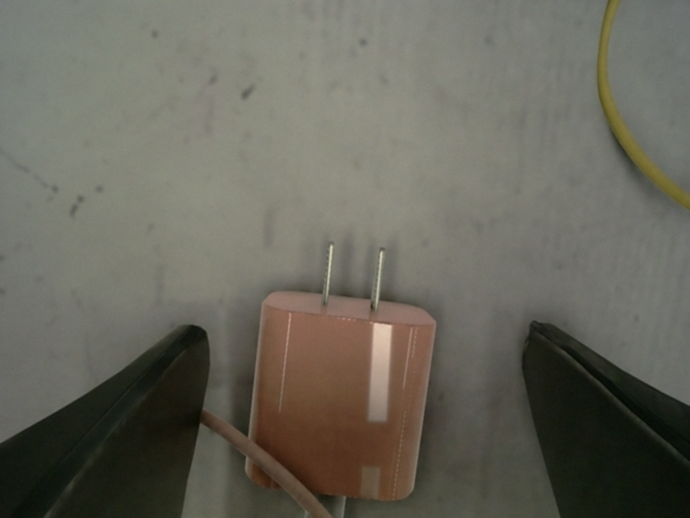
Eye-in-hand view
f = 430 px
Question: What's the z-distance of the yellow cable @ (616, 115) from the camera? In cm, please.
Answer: 11.8 centimetres

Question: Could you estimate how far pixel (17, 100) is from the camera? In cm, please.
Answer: 11.9 centimetres

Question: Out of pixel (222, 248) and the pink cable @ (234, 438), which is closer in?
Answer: The pink cable @ (234, 438)

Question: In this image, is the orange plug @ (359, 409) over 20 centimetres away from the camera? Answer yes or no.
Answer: No

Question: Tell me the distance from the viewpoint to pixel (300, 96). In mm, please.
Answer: 119 millimetres

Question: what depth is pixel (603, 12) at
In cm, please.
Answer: 11.8 centimetres

